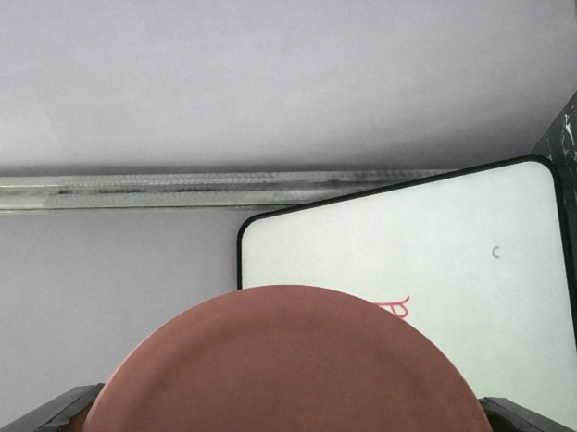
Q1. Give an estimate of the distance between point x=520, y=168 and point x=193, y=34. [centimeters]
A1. About 27.9 centimeters.

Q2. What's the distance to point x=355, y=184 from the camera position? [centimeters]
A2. 80.8 centimeters.

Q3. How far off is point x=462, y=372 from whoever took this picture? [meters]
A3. About 0.664 meters from the camera.

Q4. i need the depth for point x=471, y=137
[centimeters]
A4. I'd estimate 77.4 centimeters.

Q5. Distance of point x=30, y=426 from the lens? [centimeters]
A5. It's about 10.6 centimeters away.

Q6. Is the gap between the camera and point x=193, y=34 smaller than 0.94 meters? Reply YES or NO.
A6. YES

